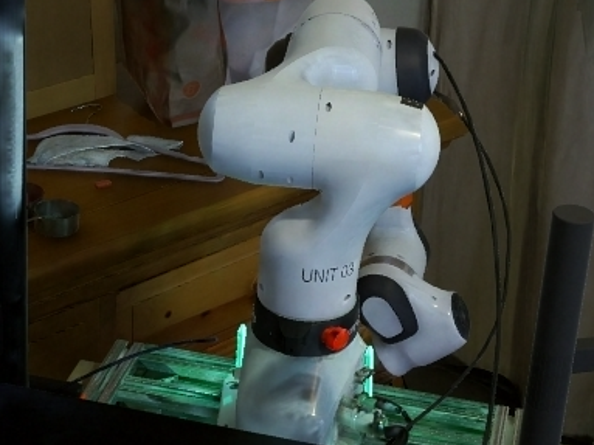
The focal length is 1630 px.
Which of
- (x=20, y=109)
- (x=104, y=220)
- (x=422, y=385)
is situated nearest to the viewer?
(x=20, y=109)

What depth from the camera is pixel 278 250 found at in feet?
5.757

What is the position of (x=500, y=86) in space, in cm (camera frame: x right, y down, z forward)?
(38.8, -26.1, 313.2)

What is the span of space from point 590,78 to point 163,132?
880 mm

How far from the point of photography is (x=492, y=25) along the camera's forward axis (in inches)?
122.06

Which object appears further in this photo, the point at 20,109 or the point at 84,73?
the point at 84,73

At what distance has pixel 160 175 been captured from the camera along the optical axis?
2.275 meters

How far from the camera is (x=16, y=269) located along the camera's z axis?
1.625 metres

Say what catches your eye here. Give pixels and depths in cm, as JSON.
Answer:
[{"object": "metal measuring cup", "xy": [50, 228], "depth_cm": 209.9}, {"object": "cloth", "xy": [65, 144], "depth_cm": 231.0}]

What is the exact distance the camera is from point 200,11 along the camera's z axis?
2.421 meters

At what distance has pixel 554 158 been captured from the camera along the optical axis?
2.980 metres

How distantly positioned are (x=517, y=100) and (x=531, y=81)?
8.1cm

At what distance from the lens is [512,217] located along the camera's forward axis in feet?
10.511

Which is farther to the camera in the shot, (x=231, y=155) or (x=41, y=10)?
(x=41, y=10)

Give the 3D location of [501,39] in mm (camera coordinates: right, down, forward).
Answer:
(386, -346, 3094)

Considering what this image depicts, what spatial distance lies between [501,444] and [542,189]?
1.224 meters

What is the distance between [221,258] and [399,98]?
2.237ft

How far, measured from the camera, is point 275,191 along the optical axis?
7.509 feet
